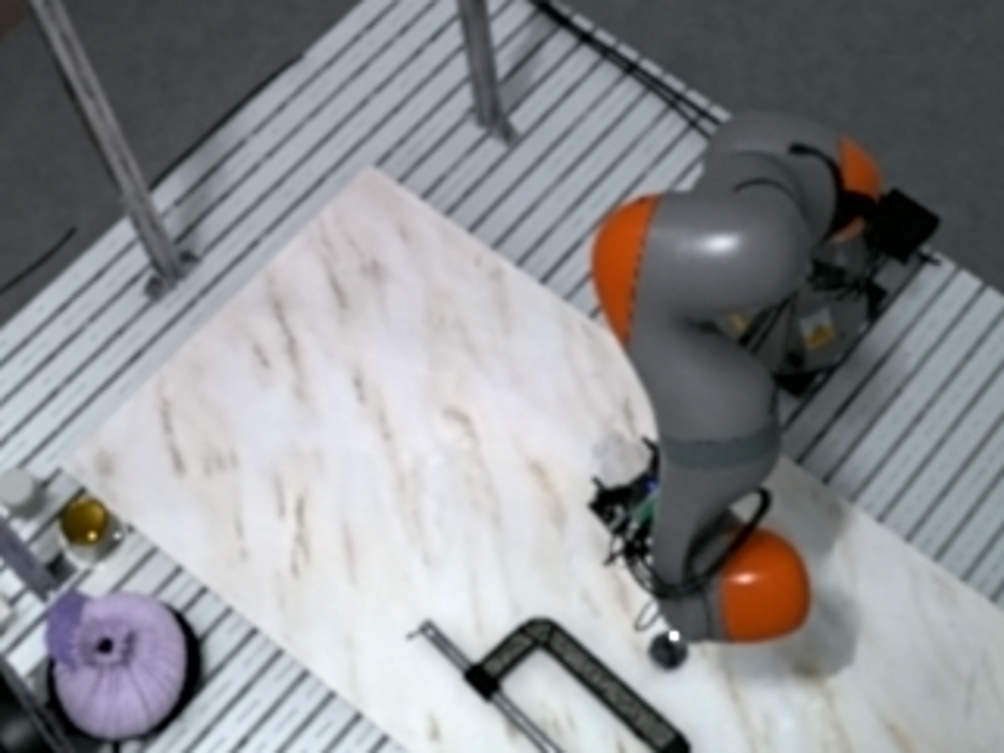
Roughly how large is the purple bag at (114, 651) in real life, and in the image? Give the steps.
Real size ~ 17.8 cm
Opposite edges: (114, 593), (114, 740)
Size in pixels = 740 - 593 = 147 px
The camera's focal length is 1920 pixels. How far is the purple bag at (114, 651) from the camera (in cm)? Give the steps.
Distance = focal length * real size / size in pixels = 1920 * 17.8 / 147 = 232.5 cm
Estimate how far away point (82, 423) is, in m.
2.57
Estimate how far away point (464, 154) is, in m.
2.80
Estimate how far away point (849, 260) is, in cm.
262.3
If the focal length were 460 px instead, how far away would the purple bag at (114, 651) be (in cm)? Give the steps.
Distance = focal length * real size / size in pixels = 460 * 17.8 / 147 = 55.7 cm
